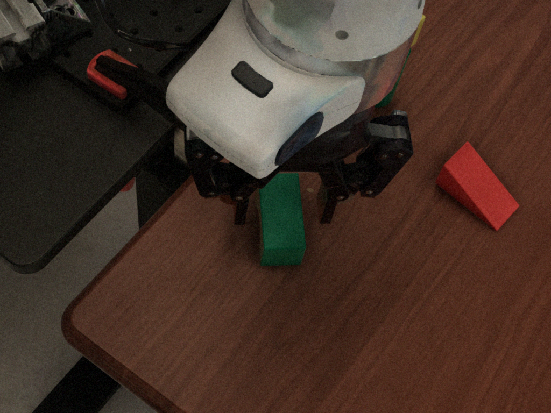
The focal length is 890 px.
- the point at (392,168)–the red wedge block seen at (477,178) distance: 13.2 cm.
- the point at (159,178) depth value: 74.9 cm.
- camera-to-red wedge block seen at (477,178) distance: 66.6 cm.
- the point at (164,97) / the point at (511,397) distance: 32.1 cm.
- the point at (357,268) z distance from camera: 63.9 cm.
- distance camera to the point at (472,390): 60.4 cm.
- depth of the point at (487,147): 70.2 cm.
